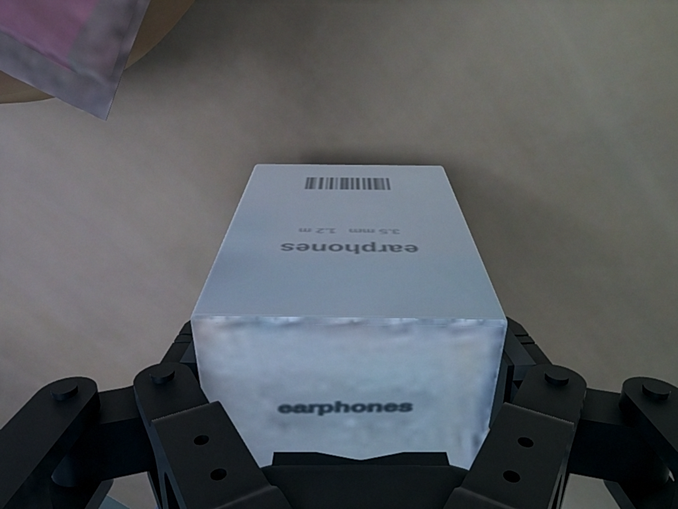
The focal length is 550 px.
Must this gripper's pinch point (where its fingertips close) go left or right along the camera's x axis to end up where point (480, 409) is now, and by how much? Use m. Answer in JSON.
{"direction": "right", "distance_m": 0.028}

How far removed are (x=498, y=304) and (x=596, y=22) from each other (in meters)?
0.13

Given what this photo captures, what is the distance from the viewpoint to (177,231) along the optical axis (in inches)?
9.41

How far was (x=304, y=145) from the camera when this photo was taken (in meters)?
0.22

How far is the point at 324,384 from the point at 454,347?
0.03m

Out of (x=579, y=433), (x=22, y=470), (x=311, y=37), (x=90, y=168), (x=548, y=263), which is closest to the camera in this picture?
(x=22, y=470)

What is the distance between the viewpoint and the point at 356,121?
214 millimetres

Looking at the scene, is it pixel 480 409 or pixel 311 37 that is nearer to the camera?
pixel 480 409

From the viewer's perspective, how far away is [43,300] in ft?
0.84

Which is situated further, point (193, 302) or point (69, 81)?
point (193, 302)

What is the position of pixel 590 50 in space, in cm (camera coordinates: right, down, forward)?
(9.2, -7.4, 20.1)

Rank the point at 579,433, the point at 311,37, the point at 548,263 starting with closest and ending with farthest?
the point at 579,433 < the point at 311,37 < the point at 548,263

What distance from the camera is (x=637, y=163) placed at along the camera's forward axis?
0.22 metres

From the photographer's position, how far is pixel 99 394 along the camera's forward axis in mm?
120

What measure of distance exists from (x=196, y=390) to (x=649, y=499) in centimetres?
9.5

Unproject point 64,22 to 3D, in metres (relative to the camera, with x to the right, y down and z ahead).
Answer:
(-0.055, -0.047, 0.111)

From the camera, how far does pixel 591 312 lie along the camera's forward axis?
260 millimetres

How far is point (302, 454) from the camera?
98mm

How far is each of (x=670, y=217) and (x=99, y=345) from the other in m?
0.27

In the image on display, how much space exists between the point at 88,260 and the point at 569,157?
0.21 m

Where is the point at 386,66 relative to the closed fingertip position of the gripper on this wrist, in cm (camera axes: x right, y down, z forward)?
(1.4, -9.1, 4.1)

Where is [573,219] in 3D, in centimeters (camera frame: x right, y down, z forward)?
(10.0, -1.5, 23.5)

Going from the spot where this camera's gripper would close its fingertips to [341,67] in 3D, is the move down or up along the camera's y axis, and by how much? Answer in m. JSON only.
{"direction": "up", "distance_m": 0.091}

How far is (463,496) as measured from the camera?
0.252ft

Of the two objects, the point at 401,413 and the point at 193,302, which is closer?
the point at 401,413

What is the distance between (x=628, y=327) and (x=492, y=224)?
3.61 inches

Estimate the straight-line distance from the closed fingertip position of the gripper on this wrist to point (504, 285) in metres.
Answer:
0.12
